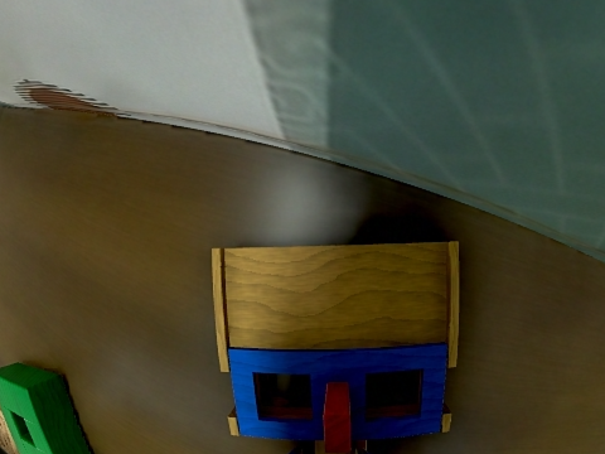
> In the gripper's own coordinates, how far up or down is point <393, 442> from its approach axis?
down: 0.9 inches
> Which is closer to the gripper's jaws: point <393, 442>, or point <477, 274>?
point <393, 442>
